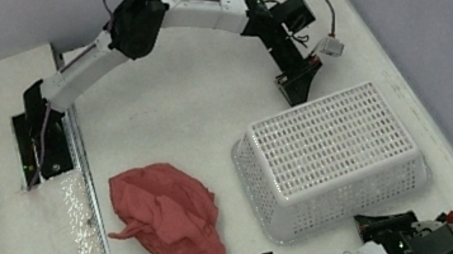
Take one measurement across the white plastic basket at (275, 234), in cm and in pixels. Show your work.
Actual size ≈ 34.2 cm
Opposite edges: (244, 194), (409, 131)
Size in the image = √((409 - 244)² + (194 - 131)²) = 177 px
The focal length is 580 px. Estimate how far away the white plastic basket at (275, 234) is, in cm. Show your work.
Depth = focal length × actual size / size in the image = 580 × 34.2 / 177 = 112.1 cm
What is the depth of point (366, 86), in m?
1.206
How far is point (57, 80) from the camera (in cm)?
115.7
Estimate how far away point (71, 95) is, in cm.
117.4
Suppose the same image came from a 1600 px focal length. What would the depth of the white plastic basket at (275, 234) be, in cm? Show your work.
Depth = focal length × actual size / size in the image = 1600 × 34.2 / 177 = 309.2 cm
